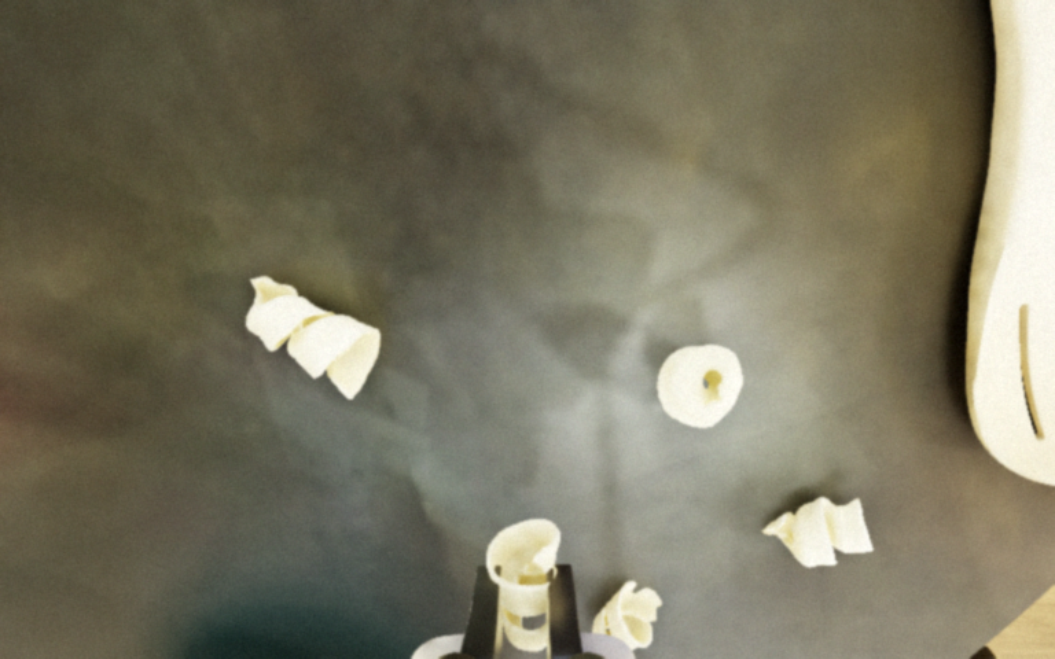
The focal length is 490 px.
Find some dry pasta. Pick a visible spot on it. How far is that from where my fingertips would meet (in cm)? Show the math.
Where the fingertips would meet: pixel (524, 597), depth ~ 14.2 cm
Dry pasta: pixel (349, 353), depth ~ 15.1 cm
Ahead = object depth - fingertip depth = 15.1 - 14.2 = 0.9 cm
Right of the fingertips ~ -5.4 cm
Down from the fingertips ~ -7.1 cm
Distance = sqrt(ahead**2 + right**2 + down**2) = sqrt(0.9**2 + (-5.4)**2 + (-7.1)**2) = 9.0 cm
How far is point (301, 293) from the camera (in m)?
0.147
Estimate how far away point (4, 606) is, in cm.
21.6
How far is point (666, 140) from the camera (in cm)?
12.4
